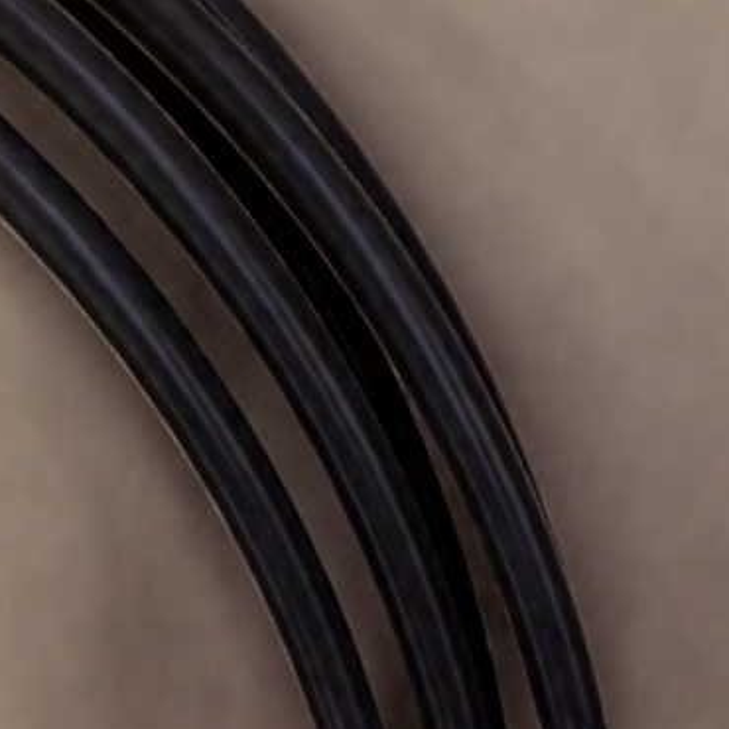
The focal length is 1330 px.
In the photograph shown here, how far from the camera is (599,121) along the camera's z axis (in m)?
0.103

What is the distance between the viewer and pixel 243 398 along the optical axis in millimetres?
106

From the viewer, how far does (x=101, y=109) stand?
0.082m

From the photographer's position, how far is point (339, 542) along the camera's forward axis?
10.9cm

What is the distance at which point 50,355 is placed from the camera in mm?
104

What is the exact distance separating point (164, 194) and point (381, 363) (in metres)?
0.023

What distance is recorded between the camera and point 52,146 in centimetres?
10.1

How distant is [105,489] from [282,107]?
37 millimetres

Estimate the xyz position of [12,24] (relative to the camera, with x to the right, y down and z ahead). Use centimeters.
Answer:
(-2.1, -2.0, 8.1)

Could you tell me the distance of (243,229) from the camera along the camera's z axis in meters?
0.084

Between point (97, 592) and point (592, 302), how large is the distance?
46 millimetres

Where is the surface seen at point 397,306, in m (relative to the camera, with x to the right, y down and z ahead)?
(0.002, -0.004, 0.086)

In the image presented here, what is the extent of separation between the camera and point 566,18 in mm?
101
